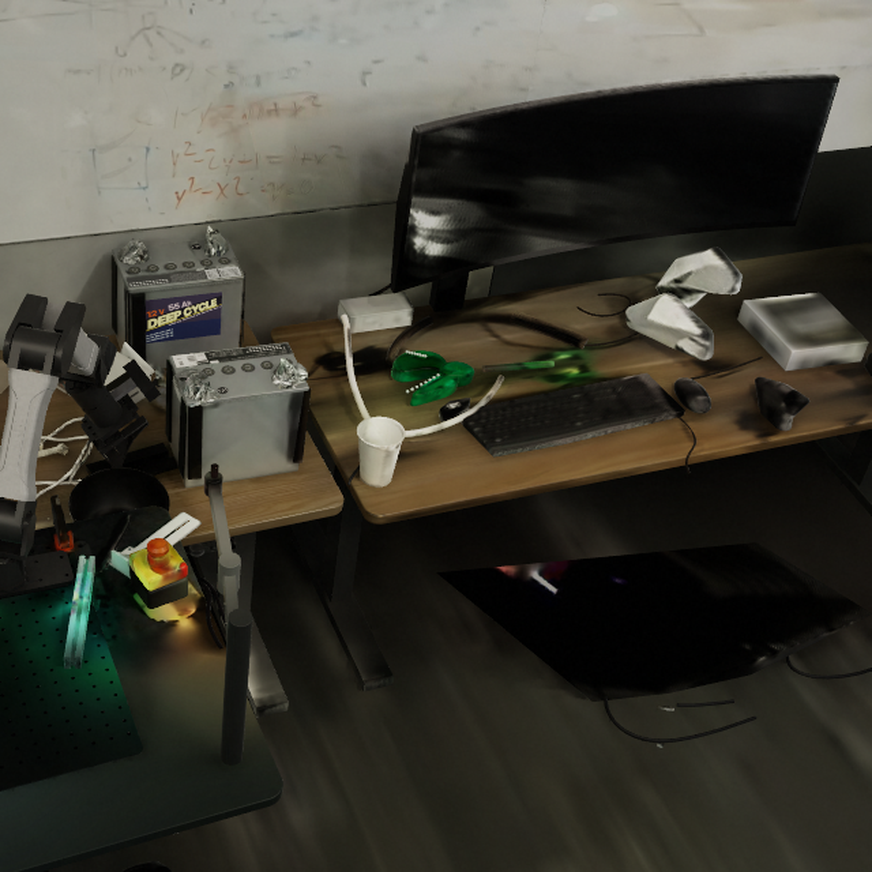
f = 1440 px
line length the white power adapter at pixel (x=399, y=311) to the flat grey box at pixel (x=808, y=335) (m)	0.91
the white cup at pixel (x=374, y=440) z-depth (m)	2.71
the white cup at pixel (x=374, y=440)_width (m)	0.07
